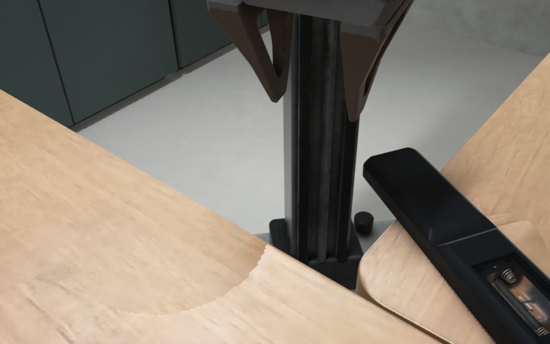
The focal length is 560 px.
The black remote located at [504, 272] and pixel [318, 324] are 117 mm apart.
The range from the camera to pixel [329, 200] is 913 mm.
The picture puts the black remote located at [504, 272] at a depth of 339 mm.
Pixel [370, 225] appears at a camera distance of 1142 mm.
The range offset of pixel [443, 71] beyond pixel [290, 209] is 1153 mm.
From the look of it, pixel [318, 324] is 330 mm from the camera.
The straight-line distance between pixel [329, 200] and pixel [443, 71] is 1364 mm.
The camera is separated from pixel [98, 59] by 1758 mm.
